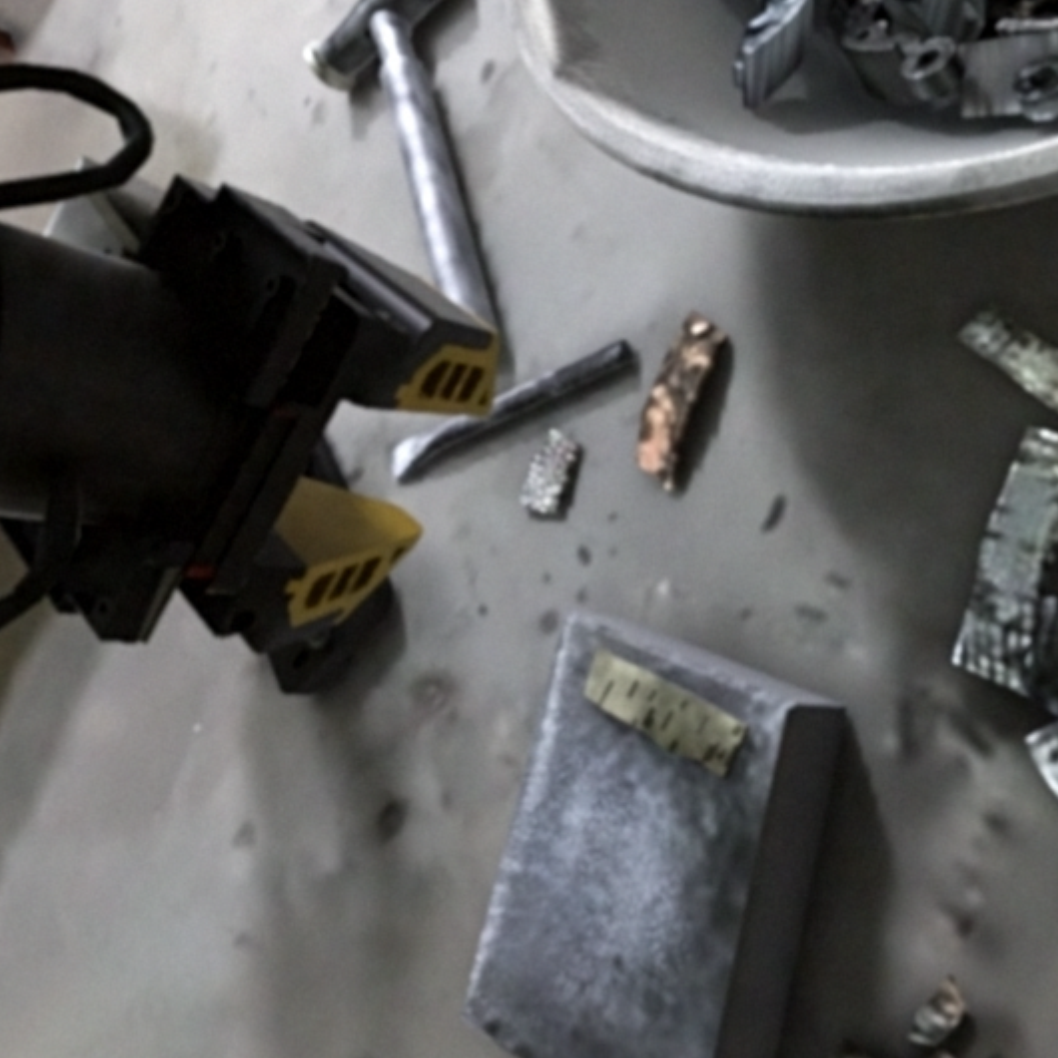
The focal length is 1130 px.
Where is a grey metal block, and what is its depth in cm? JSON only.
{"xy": [679, 899], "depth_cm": 32.4}
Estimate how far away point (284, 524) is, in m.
0.288
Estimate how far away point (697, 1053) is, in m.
0.310
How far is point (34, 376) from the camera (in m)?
0.203
